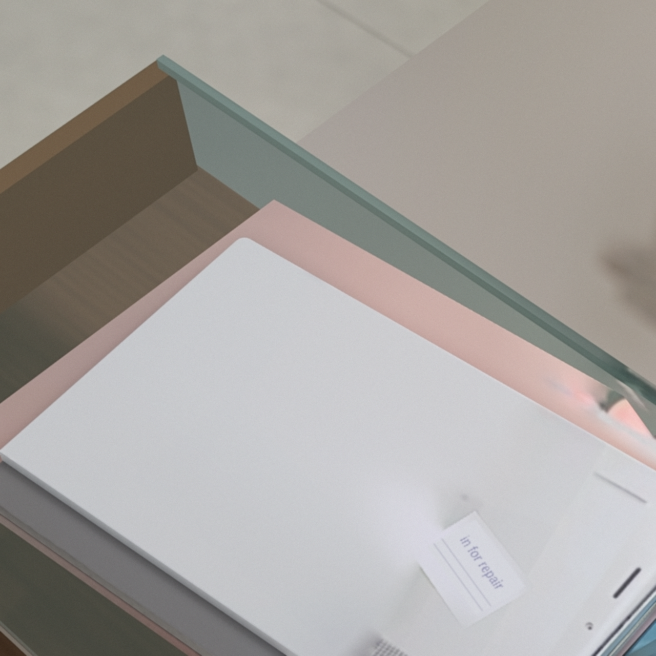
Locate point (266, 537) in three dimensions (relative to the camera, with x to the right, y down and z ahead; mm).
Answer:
(-32, 110, 1263)

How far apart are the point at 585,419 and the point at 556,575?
131 mm

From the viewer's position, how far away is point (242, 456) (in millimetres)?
1301

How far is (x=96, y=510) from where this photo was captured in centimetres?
128.9

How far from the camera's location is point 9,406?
1387mm

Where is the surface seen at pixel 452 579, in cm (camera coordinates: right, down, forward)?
(6.4, 12.9, 122.9)

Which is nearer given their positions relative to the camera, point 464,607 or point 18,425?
point 464,607

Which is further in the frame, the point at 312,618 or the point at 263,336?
the point at 263,336

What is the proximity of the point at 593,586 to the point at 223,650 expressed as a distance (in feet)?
0.627

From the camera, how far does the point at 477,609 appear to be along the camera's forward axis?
1.215 m

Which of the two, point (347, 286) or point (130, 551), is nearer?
point (130, 551)

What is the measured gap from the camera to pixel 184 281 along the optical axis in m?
1.435

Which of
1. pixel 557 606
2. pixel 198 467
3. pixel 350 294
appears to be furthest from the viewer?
pixel 350 294

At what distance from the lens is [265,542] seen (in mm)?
1260

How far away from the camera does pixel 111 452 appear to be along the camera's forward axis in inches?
51.76

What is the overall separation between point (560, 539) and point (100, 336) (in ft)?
1.072

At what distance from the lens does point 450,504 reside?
1261 mm

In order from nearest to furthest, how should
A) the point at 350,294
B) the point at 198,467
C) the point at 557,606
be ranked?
the point at 557,606 → the point at 198,467 → the point at 350,294

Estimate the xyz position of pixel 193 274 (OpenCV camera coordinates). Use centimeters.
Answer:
(-8.0, -3.2, 143.8)

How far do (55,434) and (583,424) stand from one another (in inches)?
11.50

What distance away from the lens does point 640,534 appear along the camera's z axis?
123.3cm

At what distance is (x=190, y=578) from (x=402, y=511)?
116 millimetres

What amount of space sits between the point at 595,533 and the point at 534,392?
0.424 ft
